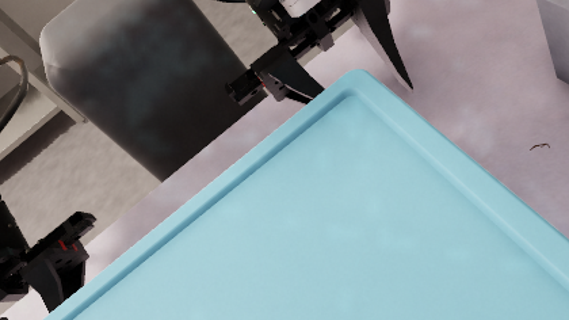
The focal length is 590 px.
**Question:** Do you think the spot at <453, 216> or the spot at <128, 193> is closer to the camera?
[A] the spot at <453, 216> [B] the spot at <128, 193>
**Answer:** [A]

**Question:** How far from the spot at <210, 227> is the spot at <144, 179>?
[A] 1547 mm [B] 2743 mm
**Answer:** [A]

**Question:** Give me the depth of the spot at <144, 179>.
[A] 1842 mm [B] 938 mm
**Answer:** [A]

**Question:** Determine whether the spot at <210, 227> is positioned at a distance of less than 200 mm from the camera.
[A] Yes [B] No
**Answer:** [B]

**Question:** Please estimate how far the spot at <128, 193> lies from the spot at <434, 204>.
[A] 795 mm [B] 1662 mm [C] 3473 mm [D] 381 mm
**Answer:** [B]

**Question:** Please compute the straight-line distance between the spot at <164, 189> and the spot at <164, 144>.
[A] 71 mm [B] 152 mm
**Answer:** [B]

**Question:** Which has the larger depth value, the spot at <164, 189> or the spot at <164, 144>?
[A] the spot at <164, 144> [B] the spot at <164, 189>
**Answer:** [A]

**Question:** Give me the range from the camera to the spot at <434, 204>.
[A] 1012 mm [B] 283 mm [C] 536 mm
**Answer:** [B]

